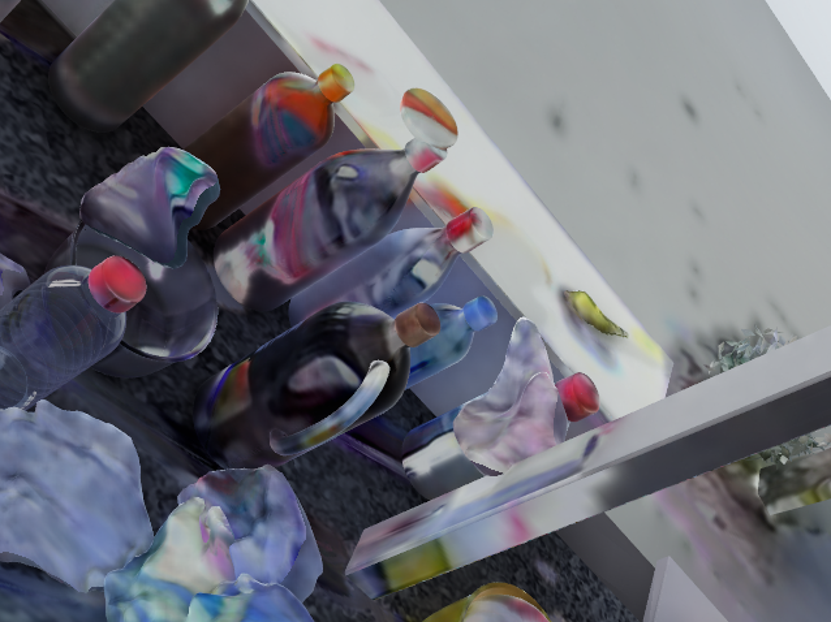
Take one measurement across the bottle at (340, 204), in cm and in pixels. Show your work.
Physical span: about 8.7 cm
Edge pixels: (312, 167), (373, 246)
Span in the image = sqrt((373 - 312)^2 + (246 - 167)^2) = 100 px
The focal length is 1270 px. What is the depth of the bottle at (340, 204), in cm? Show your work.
Distance from the camera = focal length * physical span / span in the image = 1270 * 8.7 / 100 = 110.5 cm
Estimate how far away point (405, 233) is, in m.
1.178
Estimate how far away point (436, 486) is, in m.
1.305
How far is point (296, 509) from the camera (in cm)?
107.0
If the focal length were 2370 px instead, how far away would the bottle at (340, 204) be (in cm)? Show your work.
Distance from the camera = focal length * physical span / span in the image = 2370 * 8.7 / 100 = 206.2 cm
